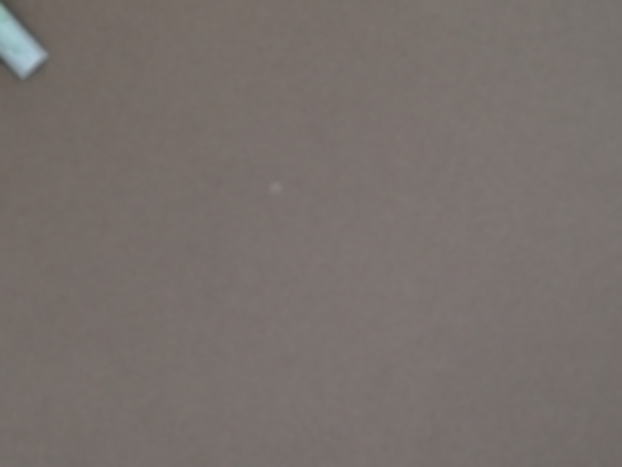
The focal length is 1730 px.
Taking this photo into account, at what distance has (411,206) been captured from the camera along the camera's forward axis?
2.605ft

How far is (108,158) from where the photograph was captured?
761mm

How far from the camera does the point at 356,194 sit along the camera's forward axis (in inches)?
31.02

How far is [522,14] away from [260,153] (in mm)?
143

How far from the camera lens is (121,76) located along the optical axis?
2.508 feet

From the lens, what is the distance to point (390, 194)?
0.792 m

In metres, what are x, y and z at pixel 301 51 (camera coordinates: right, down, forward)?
(-0.004, -0.083, 0.786)

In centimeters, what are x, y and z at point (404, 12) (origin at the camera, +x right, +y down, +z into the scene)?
(4.3, -10.2, 79.9)

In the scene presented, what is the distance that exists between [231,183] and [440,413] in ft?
0.465

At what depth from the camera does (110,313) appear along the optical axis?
0.756 m

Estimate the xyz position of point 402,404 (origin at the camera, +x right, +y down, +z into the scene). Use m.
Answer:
(0.041, 0.077, 0.787)

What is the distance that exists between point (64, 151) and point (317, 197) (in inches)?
4.57

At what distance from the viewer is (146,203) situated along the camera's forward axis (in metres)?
0.764

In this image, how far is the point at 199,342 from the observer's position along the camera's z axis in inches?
30.14

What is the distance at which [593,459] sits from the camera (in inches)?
31.81
